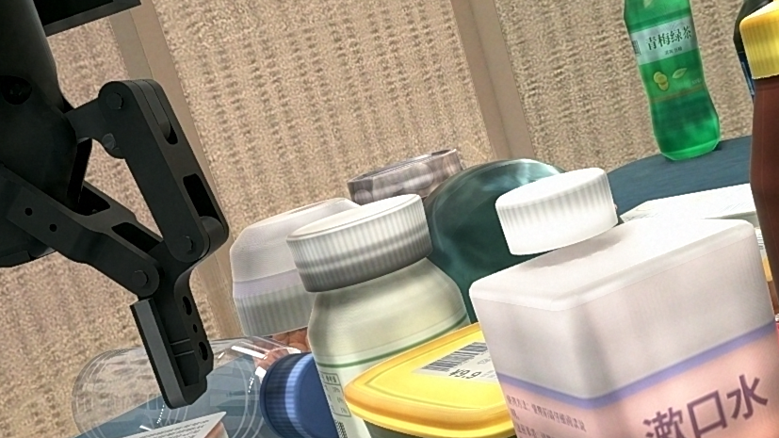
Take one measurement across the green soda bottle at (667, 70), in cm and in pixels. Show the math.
True size ≈ 5.6 cm
Edge pixels: (641, 77), (701, 62)
Size in pixels = sqrt((701 - 641)^2 + (77 - 62)^2) = 62 px
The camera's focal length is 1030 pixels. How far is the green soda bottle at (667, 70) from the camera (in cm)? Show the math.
Distance = focal length * true size / size in pixels = 1030 * 5.6 / 62 = 93.0 cm
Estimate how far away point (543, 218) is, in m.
0.25
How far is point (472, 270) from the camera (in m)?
0.41
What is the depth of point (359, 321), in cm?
36.8
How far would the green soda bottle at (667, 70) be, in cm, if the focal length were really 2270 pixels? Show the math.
Distance = focal length * true size / size in pixels = 2270 * 5.6 / 62 = 205.0 cm
